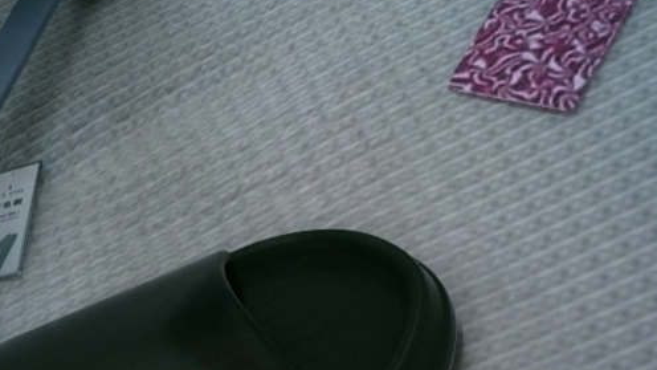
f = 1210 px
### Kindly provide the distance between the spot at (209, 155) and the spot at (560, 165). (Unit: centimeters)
approx 16.3 cm

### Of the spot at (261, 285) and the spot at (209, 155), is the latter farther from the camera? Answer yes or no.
yes

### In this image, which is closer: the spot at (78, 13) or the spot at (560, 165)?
It's the spot at (560, 165).

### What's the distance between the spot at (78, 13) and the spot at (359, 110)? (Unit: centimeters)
Best guess: 20.8 cm.

